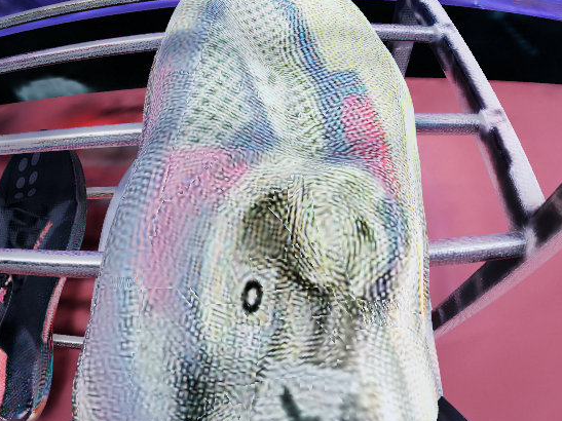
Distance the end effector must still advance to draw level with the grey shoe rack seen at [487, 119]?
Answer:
~106mm.
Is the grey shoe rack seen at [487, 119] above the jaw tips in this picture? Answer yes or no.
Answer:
Yes.
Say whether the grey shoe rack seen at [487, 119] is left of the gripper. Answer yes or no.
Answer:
No.
